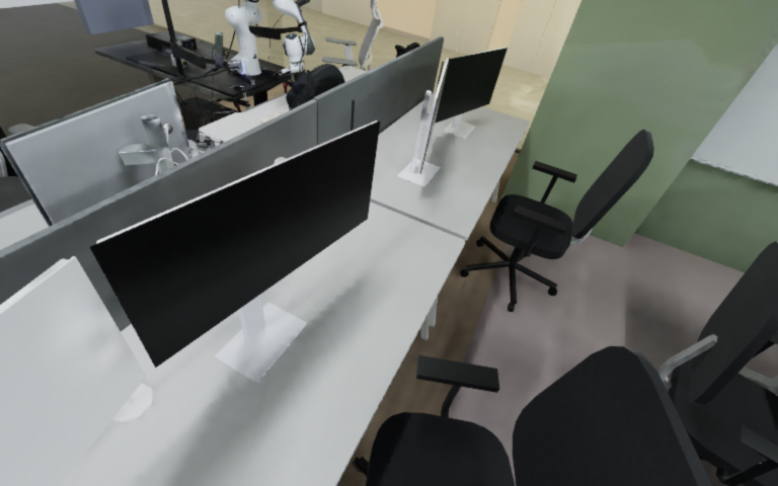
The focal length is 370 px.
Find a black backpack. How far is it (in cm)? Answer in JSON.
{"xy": [308, 90], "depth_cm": 161.6}
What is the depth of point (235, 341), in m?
1.136
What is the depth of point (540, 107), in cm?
268.1
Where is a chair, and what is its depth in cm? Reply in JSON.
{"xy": [376, 23], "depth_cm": 357.8}
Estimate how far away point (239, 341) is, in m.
1.138
